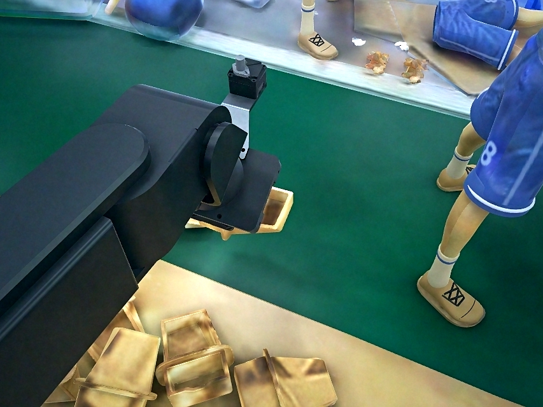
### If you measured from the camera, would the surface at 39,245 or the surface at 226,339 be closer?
the surface at 39,245

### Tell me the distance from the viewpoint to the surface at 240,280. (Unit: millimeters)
roughly 519 millimetres

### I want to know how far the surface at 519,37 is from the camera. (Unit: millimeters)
roughly 785 millimetres

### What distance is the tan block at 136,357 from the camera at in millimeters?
roughly 416 millimetres

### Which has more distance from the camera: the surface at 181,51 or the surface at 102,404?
the surface at 181,51

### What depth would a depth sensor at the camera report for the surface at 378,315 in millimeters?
roughly 493 millimetres

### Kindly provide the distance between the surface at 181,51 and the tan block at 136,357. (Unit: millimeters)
roughly 544 millimetres

